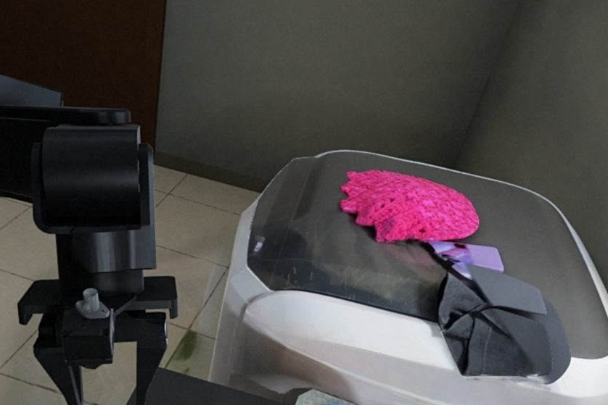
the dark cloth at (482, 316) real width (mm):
164
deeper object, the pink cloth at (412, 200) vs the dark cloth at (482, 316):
pink cloth
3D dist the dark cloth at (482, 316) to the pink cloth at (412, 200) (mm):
245
